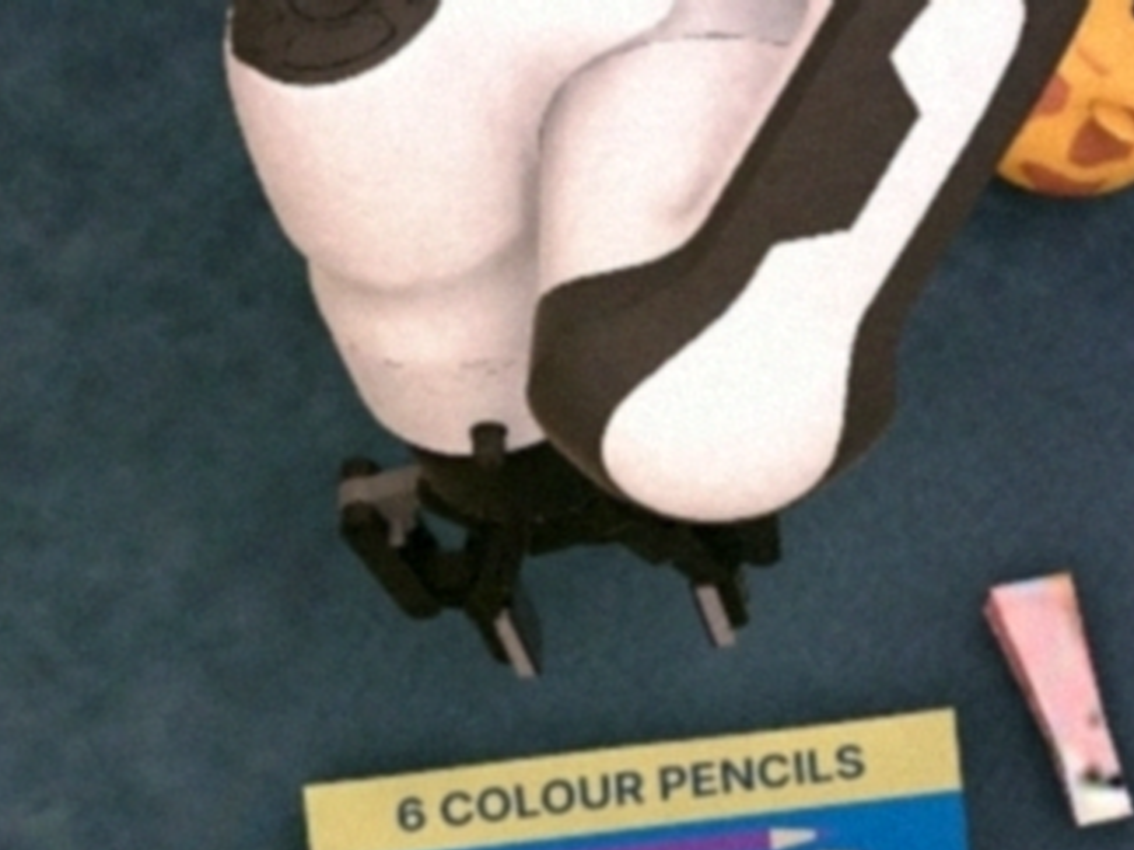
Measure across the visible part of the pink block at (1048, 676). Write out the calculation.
Physical span ~ 8.4 cm
Endpoints: (1023, 581), (1088, 825)
Span in the image = sqrt((1088 - 1023)**2 + (825 - 581)**2) = 253 px
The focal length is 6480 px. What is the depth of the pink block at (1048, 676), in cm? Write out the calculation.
Distance from the camera = focal length * physical span / span in the image = 6480 * 8.4 / 253 = 215.1 cm
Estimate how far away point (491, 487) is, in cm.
192.7
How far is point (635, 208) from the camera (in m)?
1.75
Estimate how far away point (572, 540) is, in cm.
199.7
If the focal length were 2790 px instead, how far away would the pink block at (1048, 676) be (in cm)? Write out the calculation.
Distance from the camera = focal length * physical span / span in the image = 2790 * 8.4 / 253 = 92.6 cm
